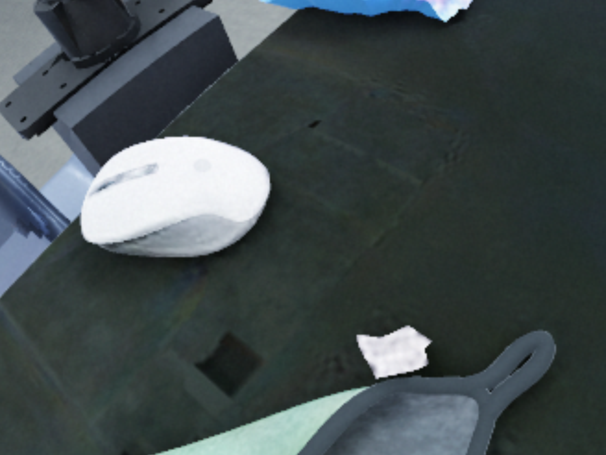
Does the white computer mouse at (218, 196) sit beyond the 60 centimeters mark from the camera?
no
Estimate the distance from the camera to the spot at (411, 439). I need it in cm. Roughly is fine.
18 centimeters
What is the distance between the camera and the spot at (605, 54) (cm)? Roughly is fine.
28 centimeters
